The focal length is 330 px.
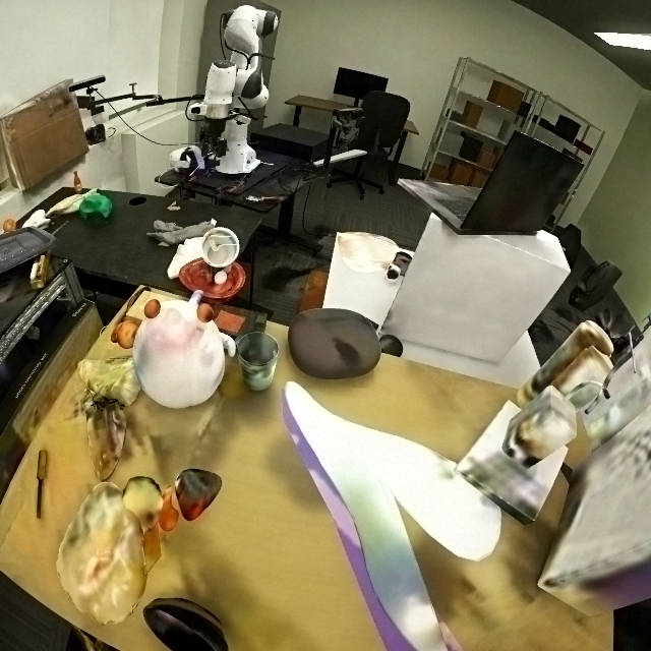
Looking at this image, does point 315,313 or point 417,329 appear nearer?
point 315,313

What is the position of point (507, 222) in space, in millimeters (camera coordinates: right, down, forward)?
(436, -248, 694)

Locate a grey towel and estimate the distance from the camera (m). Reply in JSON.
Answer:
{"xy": [166, 233], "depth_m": 0.937}

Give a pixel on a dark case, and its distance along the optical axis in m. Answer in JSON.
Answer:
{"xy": [346, 352], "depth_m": 0.681}

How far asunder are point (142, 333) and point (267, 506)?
354 mm

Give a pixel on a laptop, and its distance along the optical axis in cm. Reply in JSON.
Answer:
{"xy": [519, 174], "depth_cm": 56.2}

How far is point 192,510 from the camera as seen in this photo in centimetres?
45.8

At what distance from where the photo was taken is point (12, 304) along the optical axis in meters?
0.581

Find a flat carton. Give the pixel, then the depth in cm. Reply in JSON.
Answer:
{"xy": [38, 152], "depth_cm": 107.2}

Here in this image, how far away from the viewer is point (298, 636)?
35.5 cm

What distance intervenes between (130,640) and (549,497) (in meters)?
0.877

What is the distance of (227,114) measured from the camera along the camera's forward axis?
853 mm

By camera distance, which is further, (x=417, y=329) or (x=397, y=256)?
(x=397, y=256)

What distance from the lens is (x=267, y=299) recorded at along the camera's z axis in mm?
1937

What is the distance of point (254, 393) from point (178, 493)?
254 millimetres

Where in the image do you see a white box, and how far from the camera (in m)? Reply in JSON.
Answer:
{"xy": [447, 301], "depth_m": 0.858}

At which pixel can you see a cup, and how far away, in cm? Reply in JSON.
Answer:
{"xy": [253, 370], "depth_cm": 58.9}

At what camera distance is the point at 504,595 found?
0.423m

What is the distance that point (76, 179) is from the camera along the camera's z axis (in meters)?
1.056

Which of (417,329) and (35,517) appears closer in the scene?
(35,517)

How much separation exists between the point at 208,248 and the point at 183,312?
0.387 m

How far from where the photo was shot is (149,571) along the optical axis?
37.4 cm

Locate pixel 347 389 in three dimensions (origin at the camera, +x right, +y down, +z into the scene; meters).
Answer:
(0.047, 0.136, 0.703)
